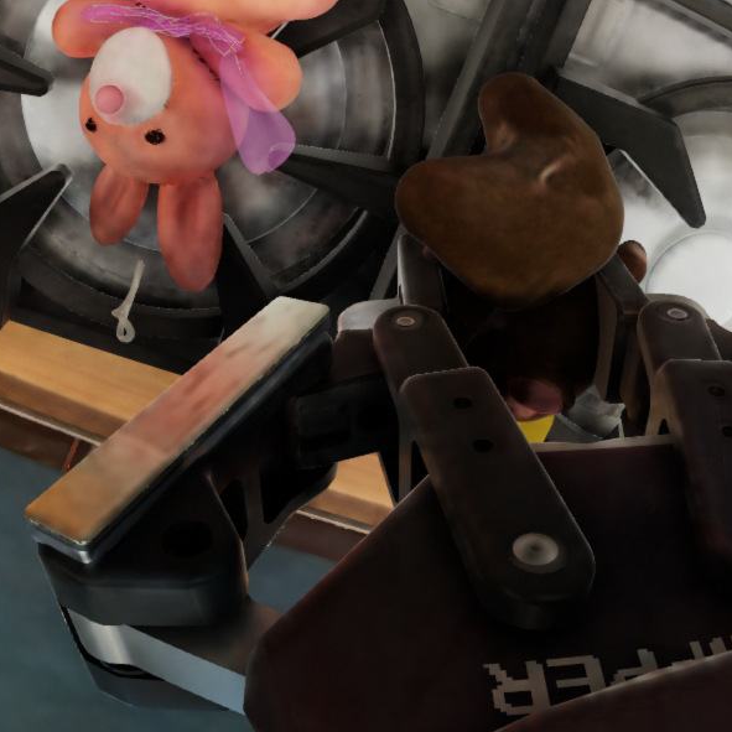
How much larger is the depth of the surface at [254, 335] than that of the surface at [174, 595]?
3.4 cm
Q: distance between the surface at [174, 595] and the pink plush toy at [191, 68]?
9.9 cm
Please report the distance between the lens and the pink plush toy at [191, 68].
13.5 cm
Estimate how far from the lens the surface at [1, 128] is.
17.2 cm
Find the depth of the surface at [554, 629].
7.4 cm
